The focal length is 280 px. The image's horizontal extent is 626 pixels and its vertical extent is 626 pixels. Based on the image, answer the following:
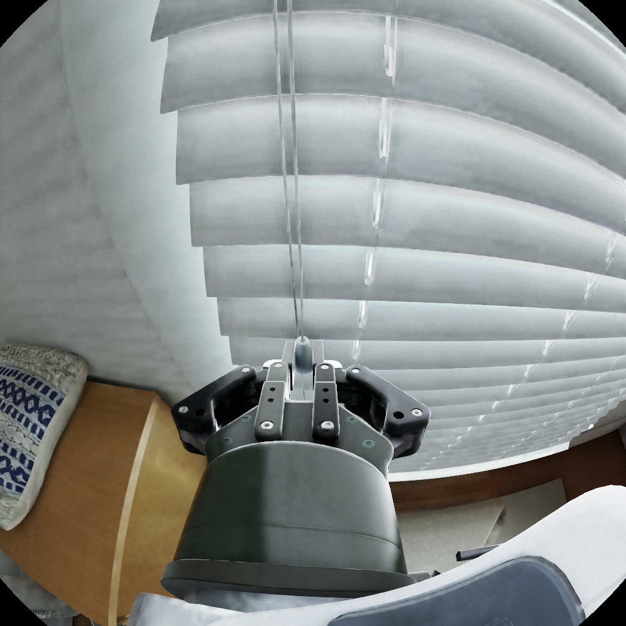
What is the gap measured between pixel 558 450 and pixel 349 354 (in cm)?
88.5

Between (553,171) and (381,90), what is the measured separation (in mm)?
125

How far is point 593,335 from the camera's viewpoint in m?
0.210

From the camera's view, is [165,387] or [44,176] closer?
[44,176]

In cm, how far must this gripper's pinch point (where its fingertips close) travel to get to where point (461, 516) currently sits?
122.3

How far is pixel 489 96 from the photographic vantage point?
0.093m

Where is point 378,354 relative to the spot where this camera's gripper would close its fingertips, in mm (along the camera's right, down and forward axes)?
(65, 7, 33)

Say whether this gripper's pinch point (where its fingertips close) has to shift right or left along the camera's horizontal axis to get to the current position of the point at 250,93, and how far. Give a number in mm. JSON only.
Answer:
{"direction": "left", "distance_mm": 22}

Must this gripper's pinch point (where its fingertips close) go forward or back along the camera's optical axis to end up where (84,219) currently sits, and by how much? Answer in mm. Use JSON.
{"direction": "forward", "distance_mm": 20}

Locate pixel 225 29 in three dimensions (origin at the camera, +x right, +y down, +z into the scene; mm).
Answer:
(-44, -144, 87)

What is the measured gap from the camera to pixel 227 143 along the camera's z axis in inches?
5.06

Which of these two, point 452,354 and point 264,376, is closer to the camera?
point 264,376

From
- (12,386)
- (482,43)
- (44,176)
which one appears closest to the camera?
(482,43)

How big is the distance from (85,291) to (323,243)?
36.8 centimetres

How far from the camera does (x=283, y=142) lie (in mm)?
106

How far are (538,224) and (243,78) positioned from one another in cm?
20.3

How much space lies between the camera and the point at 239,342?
0.250 m

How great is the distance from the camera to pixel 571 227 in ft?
0.473

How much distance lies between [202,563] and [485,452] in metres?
0.691

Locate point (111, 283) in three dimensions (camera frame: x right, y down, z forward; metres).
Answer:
(-0.263, -0.038, 0.304)

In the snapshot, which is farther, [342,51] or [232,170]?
[232,170]

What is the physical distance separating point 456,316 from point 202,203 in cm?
20.7

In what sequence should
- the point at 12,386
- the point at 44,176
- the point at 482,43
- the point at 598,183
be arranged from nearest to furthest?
1. the point at 482,43
2. the point at 598,183
3. the point at 44,176
4. the point at 12,386

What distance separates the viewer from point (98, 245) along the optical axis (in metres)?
0.260

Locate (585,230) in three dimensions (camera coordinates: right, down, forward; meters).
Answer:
(0.217, -0.065, 0.143)

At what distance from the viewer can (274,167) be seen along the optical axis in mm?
133

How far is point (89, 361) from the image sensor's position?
0.461 m
